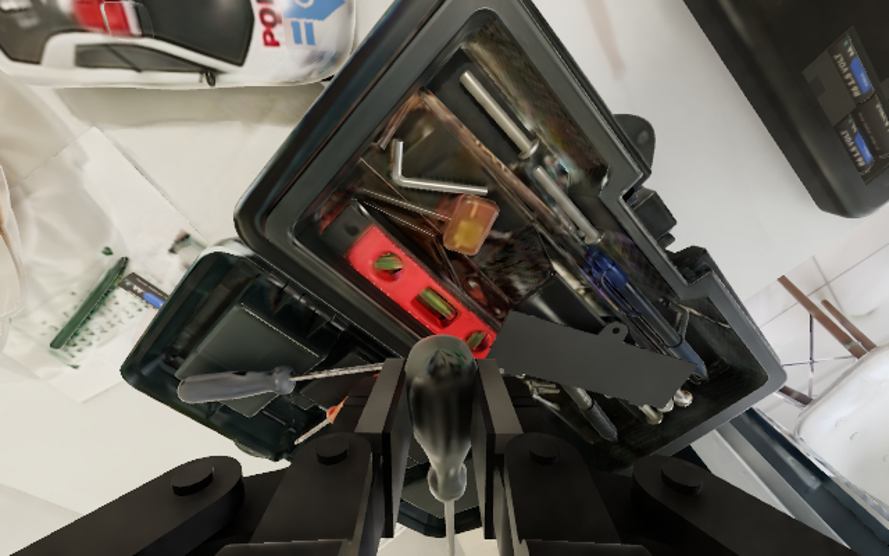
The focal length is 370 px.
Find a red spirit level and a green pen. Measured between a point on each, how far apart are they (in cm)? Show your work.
Red spirit level: pixel (374, 249), depth: about 18.8 cm
Green pen: pixel (68, 327), depth: about 29.2 cm
Difference across the image: about 26.9 cm
Depth difference = 29.2 - 18.8 = 10.4 cm
Distance = sqrt(difference across the image^2 + depth difference^2) = sqrt(26.9^2 + 10.4^2) = 28.8 cm
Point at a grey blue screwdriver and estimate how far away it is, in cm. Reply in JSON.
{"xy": [284, 377], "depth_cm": 22.3}
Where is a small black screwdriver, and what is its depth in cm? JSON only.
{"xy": [429, 410], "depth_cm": 8.7}
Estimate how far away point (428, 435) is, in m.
0.094
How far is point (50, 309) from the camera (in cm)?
29.3
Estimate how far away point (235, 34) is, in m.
0.182
